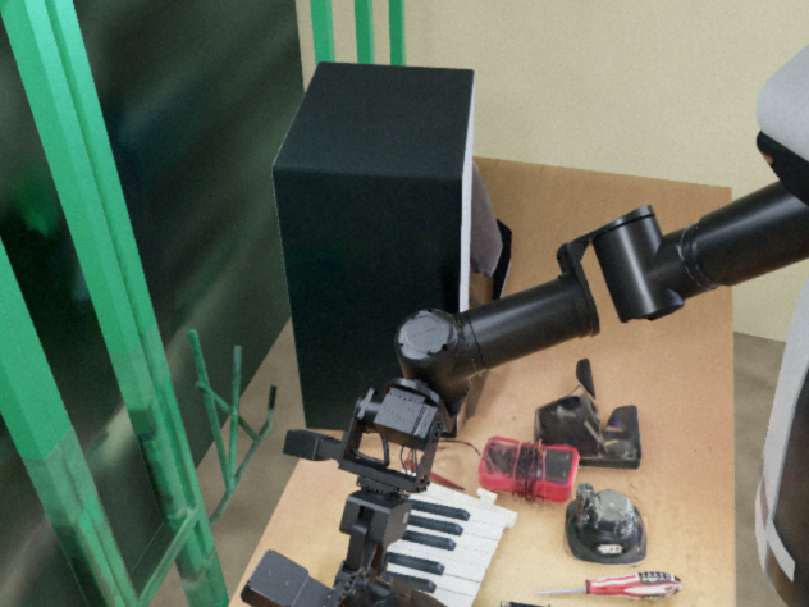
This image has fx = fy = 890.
Is the black speaker driver more than 0.27 m wide, edge to edge?

No

Distance of the black speaker driver from the lens, in m? No need to be exact. Answer in a sentence.

In this image, the depth of the black speaker driver is roughly 1.15 m.

How far is the black speaker driver located at 608,520 located from the red white screwdriver located at 635,588, in m? No need to be exact. Answer in a sentence.

Going straight from the black speaker driver located at 608,520 to the red white screwdriver located at 635,588 covers 0.09 m.

